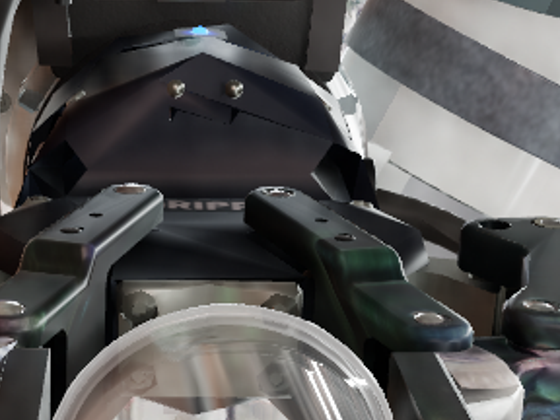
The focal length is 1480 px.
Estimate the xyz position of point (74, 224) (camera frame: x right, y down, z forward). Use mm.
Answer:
(-34, 2, 241)

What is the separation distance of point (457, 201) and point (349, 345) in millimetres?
195

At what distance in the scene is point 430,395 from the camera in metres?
0.195

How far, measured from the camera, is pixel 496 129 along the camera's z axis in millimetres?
412

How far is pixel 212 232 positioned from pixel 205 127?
0.097ft

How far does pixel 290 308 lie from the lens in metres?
0.244

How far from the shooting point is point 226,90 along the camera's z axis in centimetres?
28.6

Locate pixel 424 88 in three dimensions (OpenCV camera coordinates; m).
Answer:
(0.040, -0.033, 0.418)

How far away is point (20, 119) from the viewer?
35.1 cm

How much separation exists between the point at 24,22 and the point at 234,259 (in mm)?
117

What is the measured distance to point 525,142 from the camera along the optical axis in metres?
0.412

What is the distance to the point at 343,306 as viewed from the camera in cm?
23.1

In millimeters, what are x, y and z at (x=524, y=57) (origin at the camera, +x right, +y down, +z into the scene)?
(65, -41, 410)

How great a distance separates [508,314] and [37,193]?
4.22 inches

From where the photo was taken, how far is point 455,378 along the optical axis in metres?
0.205

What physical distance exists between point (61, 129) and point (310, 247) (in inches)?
2.75

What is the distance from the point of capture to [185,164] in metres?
0.290
